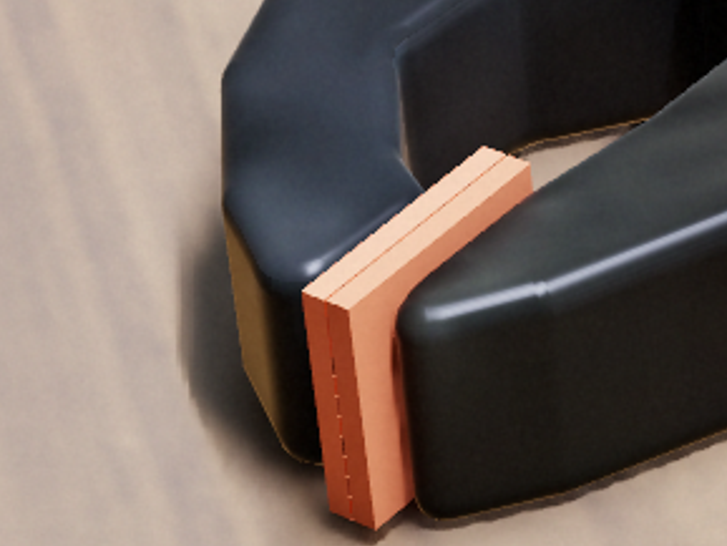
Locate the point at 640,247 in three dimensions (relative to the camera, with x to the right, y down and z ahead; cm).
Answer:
(2.4, -0.2, 51.7)

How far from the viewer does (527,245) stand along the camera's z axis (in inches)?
20.42

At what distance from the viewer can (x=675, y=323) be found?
1.710ft

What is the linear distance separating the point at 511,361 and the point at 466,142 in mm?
51

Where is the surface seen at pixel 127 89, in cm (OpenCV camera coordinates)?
(-2.3, -1.8, 58.7)

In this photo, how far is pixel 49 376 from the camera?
549 mm

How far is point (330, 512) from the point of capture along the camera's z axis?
0.528 meters

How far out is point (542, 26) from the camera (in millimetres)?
563

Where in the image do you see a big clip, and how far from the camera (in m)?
[504,363], 0.516 m

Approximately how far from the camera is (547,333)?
51.5 cm

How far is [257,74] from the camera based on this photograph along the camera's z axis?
54.7 cm

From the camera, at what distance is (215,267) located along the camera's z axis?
56.1cm

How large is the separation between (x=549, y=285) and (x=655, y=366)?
1.5 centimetres
